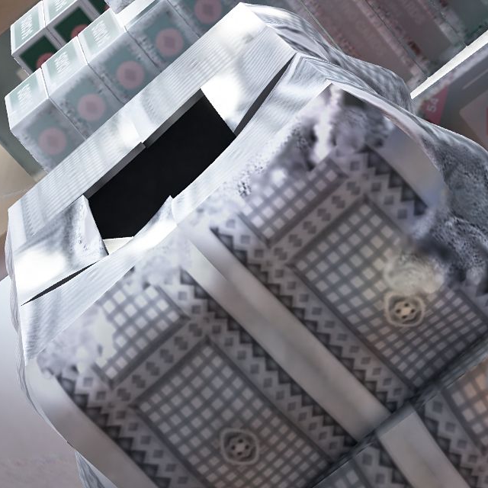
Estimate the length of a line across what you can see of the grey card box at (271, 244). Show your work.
Physical size ≈ 13.6 cm
Edges: (52, 428), (423, 119)
Size in the image = √((423 − 52)² + (428 − 119)²) = 483 px
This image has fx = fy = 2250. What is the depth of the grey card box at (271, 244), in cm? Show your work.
Depth = focal length × physical size / size in the image = 2250 × 13.6 / 483 = 63.4 cm
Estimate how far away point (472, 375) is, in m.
0.641
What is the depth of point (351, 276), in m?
0.628
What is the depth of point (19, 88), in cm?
89.6
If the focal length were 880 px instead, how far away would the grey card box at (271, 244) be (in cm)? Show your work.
Depth = focal length × physical size / size in the image = 880 × 13.6 / 483 = 24.8 cm
